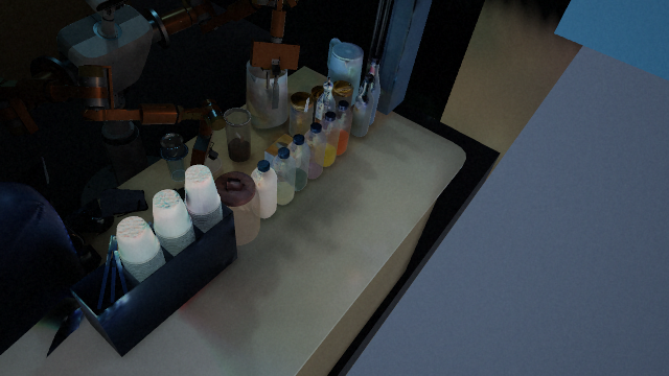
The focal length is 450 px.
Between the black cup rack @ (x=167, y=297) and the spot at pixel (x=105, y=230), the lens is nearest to the black cup rack @ (x=167, y=297).
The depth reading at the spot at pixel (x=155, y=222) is 1.12 metres.
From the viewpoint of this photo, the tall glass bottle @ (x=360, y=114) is 1.79 metres away.
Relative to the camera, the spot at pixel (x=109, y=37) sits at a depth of 1.59 metres.
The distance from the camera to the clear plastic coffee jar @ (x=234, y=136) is 1.61 metres.
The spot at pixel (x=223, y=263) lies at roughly 1.38 metres from the camera.
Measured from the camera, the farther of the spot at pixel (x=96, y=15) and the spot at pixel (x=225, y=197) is the spot at pixel (x=96, y=15).
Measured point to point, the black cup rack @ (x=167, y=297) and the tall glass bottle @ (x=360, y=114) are 0.98 metres apart.
